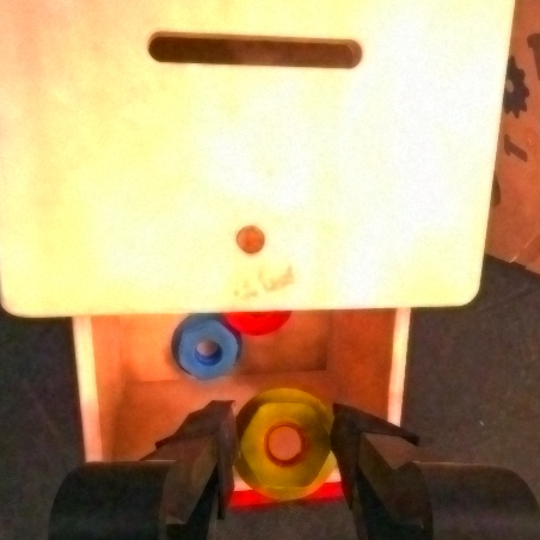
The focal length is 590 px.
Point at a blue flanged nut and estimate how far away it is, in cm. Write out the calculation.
Pixel: (186, 344)
Edge pixels: (181, 321), (230, 370)
Apparent size = √((230 − 181)² + (370 − 321)²) = 69 px
Physical size ≈ 3.3 cm
Depth = focal length × physical size ÷ apparent size = 590 × 3.3 ÷ 69 = 28.2 cm
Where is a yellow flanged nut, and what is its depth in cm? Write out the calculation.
Pixel: (259, 428)
Edge pixels: (285, 387), (285, 500)
Apparent size = 500 − 387 = 113 px
Physical size ≈ 3.5 cm
Depth = focal length × physical size ÷ apparent size = 590 × 3.5 ÷ 113 = 18.3 cm
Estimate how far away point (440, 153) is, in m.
0.179
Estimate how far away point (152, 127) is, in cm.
16.4
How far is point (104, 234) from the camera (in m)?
0.170
